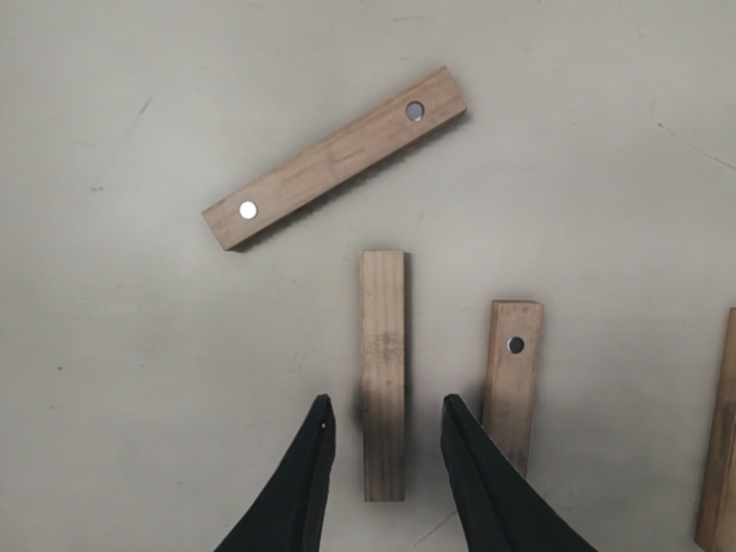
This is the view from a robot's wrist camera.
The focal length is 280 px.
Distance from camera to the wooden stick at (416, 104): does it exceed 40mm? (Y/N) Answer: Y
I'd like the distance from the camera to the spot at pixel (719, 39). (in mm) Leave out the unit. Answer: 109
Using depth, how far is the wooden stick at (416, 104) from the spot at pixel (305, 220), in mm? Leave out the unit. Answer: 62
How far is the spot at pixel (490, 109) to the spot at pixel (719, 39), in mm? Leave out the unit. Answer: 90
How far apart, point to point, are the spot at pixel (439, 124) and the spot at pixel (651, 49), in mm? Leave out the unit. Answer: 88
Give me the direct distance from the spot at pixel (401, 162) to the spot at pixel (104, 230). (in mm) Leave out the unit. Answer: 129
